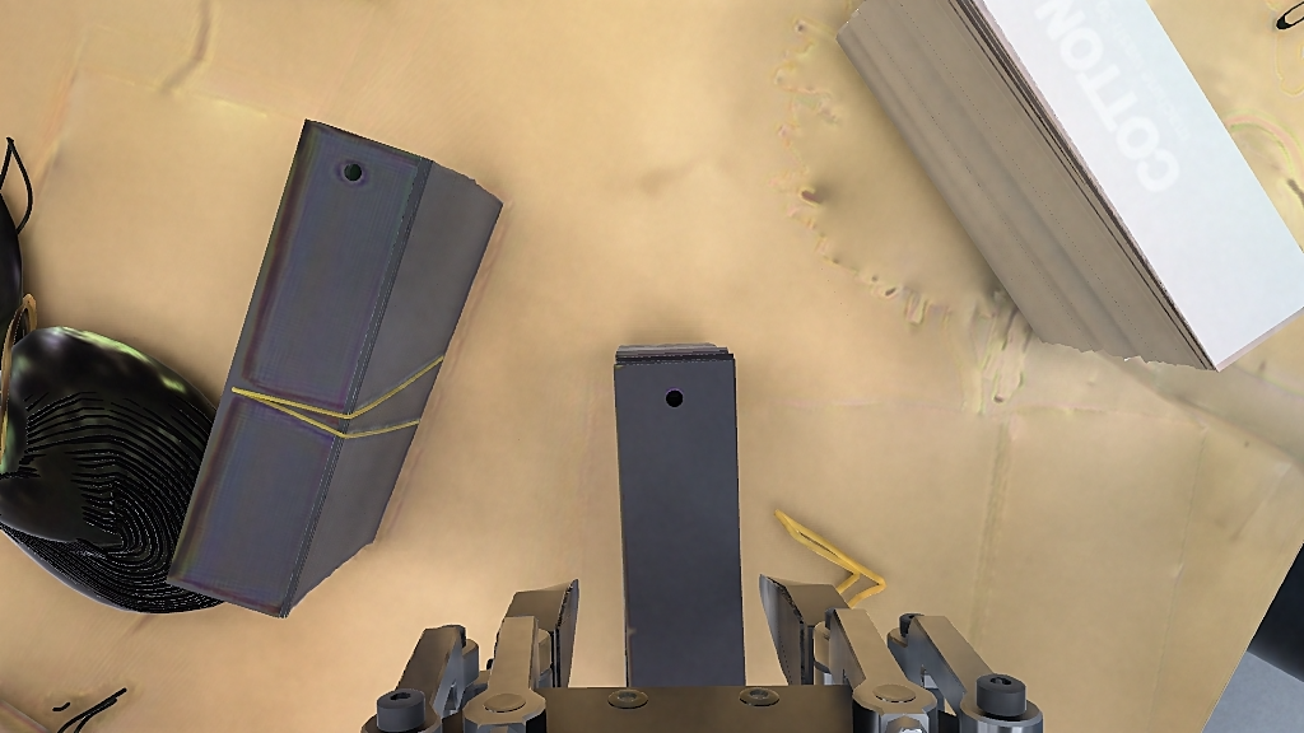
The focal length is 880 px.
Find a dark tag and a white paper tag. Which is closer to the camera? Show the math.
Dark tag: pixel (664, 504), depth: about 23.0 cm
White paper tag: pixel (1122, 52), depth: about 19.4 cm
Depths: 19.4 < 23.0
Closer: white paper tag
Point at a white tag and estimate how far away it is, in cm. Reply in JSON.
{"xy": [1011, 55], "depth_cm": 19.5}
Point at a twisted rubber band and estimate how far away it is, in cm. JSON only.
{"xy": [841, 560], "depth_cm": 30.7}
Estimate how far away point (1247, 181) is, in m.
0.196
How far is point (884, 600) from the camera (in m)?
0.312
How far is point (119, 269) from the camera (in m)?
0.302
